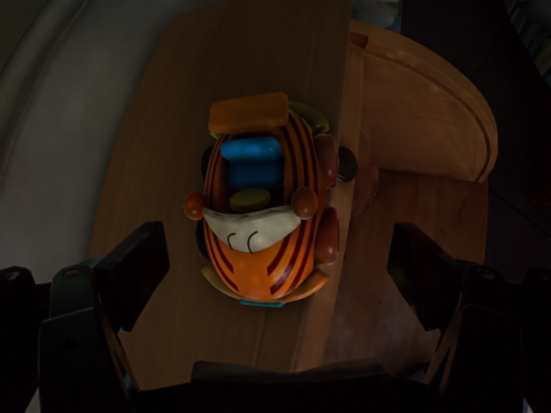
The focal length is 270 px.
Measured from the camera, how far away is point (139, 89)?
0.840ft

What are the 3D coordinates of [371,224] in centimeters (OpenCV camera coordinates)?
(21.0, 4.0, 55.5)

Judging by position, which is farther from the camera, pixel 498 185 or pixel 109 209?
pixel 498 185

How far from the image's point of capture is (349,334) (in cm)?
51.8

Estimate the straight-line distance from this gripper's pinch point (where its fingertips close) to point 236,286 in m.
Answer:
0.046

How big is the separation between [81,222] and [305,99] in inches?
11.39

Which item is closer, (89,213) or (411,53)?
(411,53)

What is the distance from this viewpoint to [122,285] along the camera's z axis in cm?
6.2

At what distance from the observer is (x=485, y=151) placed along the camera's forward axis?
0.364 m

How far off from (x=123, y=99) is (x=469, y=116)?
48.2cm

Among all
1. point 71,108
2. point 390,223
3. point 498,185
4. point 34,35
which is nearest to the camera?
point 34,35

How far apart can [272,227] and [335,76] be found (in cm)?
13.7

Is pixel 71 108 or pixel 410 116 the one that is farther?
pixel 410 116

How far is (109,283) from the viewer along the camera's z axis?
0.057 metres

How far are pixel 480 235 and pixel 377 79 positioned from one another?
438 millimetres

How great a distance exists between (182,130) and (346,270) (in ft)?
1.499

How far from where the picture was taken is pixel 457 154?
408 millimetres

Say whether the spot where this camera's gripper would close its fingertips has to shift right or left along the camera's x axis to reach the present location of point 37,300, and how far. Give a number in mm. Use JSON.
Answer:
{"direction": "left", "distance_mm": 60}

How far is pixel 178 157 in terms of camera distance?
0.697 ft

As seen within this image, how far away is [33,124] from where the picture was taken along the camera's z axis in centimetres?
18.5

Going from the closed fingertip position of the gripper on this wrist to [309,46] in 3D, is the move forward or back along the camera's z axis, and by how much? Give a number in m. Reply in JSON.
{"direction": "forward", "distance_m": 0.090}

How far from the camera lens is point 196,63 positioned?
23.4cm

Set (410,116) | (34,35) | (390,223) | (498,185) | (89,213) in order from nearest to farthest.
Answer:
(34,35) < (89,213) < (410,116) < (390,223) < (498,185)

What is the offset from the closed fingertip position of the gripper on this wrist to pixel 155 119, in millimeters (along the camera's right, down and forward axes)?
(-119, -97, 126)

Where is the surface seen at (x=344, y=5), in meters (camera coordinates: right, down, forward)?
(0.066, -0.193, 0.198)

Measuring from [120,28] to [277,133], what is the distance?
1.019ft

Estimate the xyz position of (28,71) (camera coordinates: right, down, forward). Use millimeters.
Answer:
(-232, -127, 149)
